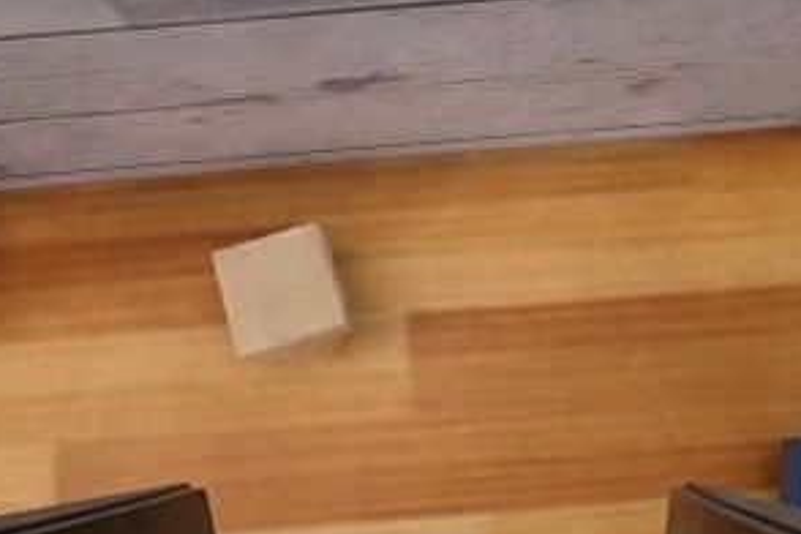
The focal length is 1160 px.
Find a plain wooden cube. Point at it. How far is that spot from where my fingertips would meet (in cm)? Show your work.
Where the fingertips would meet: pixel (439, 523), depth ~ 10.9 cm
Plain wooden cube: pixel (287, 295), depth ~ 29.6 cm
Ahead = object depth - fingertip depth = 29.6 - 10.9 = 18.7 cm
Right of the fingertips ~ -5.0 cm
Down from the fingertips ~ -1.6 cm
Distance = sqrt(ahead**2 + right**2 + down**2) = sqrt(18.7**2 + (-5.0)**2 + (-1.6)**2) = 19.4 cm
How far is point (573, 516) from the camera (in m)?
0.330
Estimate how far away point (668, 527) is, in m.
0.107
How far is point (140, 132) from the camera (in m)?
0.297
